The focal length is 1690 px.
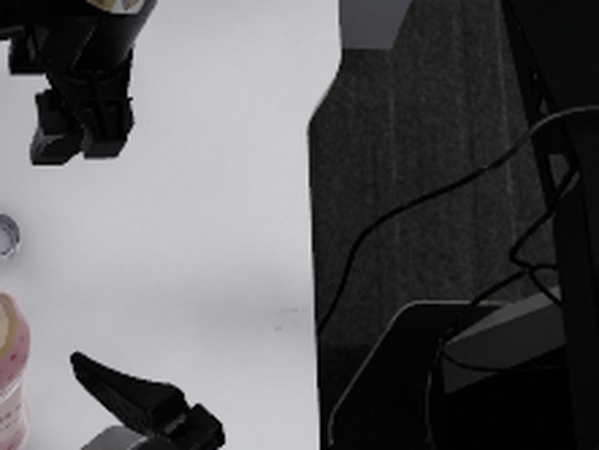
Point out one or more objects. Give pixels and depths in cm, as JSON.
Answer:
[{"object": "hollow grey cylinder", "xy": [1, 229], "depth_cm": 105.0}]

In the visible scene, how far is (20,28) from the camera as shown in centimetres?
85.4

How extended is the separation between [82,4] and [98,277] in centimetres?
23.8

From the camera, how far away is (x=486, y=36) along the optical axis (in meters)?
2.056

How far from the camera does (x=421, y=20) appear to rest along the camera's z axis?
205.2 centimetres

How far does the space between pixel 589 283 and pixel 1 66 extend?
0.406 meters

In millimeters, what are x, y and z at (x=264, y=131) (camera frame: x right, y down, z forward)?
(-23, -62, 1111)

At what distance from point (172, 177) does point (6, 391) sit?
26.5 cm

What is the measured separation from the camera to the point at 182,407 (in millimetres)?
877

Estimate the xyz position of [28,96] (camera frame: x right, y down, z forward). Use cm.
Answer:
(-17.7, -8.4, 109.6)

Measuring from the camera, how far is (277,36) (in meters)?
1.144

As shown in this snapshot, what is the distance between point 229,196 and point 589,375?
255mm

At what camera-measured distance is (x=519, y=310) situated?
1623 mm

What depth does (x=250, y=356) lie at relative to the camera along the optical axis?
1.041 meters

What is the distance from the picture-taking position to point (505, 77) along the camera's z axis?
2035mm
